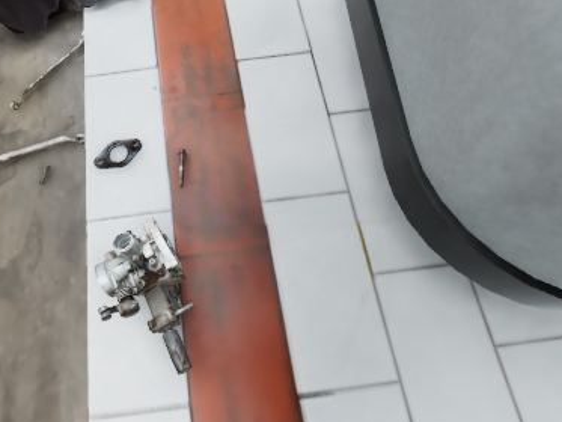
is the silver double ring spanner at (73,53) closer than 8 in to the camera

no

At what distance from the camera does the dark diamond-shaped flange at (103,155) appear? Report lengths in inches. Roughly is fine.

15

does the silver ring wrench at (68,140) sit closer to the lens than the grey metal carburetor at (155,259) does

no

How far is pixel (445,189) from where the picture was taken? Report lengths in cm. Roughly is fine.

30

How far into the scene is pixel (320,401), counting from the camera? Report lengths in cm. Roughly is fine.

33

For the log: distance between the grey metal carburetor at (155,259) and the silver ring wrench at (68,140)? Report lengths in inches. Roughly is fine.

10

